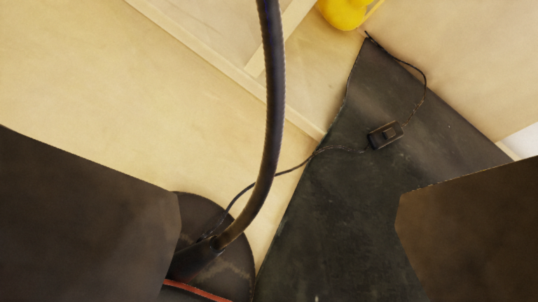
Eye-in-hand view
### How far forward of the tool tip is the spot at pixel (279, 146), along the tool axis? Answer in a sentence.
The spot at pixel (279, 146) lies ahead of the gripper tips, along the gripper axis, by 48 millimetres.

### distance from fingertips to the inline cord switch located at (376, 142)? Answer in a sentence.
Right now, the inline cord switch located at (376, 142) is 336 millimetres from the gripper tips.

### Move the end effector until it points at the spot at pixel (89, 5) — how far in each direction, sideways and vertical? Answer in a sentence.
Aligning the claw with the spot at pixel (89, 5) in the tool frame takes 175 millimetres to the left and 14 millimetres up.

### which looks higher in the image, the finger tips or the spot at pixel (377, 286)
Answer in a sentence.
The finger tips are higher in the image.

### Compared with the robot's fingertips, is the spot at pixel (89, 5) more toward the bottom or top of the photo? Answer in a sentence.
The spot at pixel (89, 5) is closer to the top edge than the robot's fingertips.

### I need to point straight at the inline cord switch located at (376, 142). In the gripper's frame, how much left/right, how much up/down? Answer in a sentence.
To line the gripper up with the inline cord switch located at (376, 142) in its own frame, it should move 116 millimetres to the right and 132 millimetres down.

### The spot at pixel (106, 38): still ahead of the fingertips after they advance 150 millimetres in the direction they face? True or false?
True

